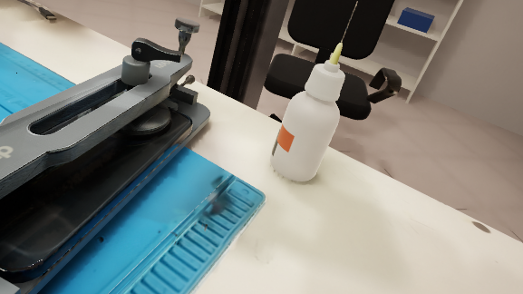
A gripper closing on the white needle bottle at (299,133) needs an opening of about 3 centimeters.
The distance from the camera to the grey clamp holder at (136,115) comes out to 21 centimeters.
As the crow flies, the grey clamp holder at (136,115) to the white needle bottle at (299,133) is 10 centimeters.
